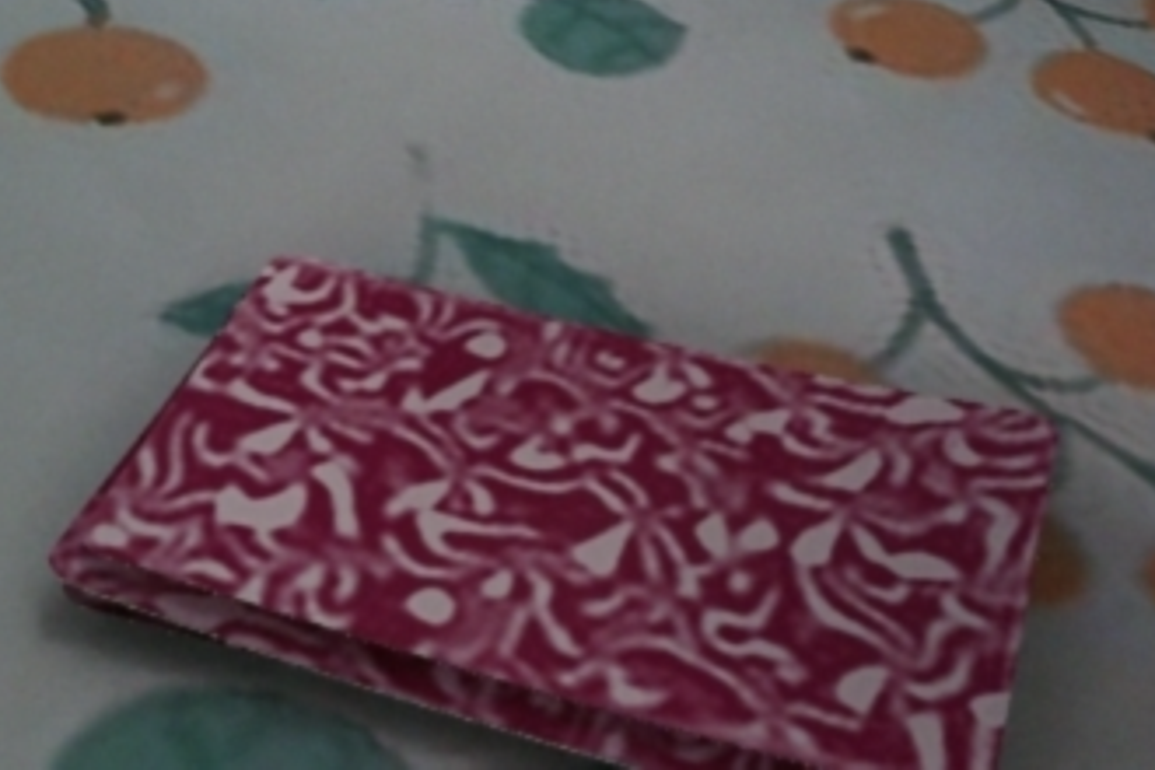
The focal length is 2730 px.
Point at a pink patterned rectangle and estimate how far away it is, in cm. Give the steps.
Pixel: (869, 551)
Edge pixels: (157, 424), (1024, 611)
Size in pixels = sqrt((1024 - 157)^2 + (611 - 424)^2) = 887 px
Real size ≈ 8.7 cm
Distance from the camera = focal length * real size / size in pixels = 2730 * 8.7 / 887 = 26.8 cm
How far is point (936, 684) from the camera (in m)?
0.253
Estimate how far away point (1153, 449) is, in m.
0.299
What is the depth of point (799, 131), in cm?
34.6
